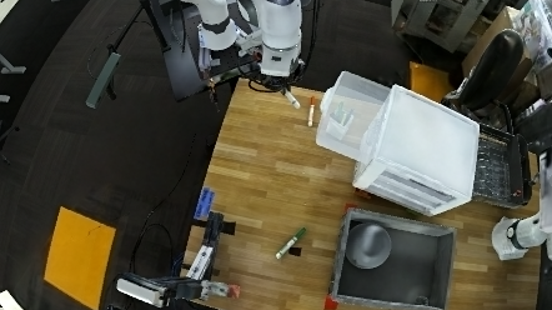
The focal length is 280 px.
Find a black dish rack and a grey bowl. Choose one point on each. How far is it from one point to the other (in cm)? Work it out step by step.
Black dish rack: pixel (483, 196), depth: about 89.4 cm
Grey bowl: pixel (372, 254), depth: about 83.6 cm
Offset across the image: about 49.3 cm
Depth offset = 89.4 - 83.6 = 5.8 cm
Straight-line distance = sqrt(offset across the image^2 + depth offset^2) = sqrt(49.3^2 + 5.8^2) = 49.6 cm
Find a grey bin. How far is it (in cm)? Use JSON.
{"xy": [420, 248], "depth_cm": 94.1}
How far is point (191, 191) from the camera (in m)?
1.759
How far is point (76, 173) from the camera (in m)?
1.766
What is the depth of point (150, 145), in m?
1.850
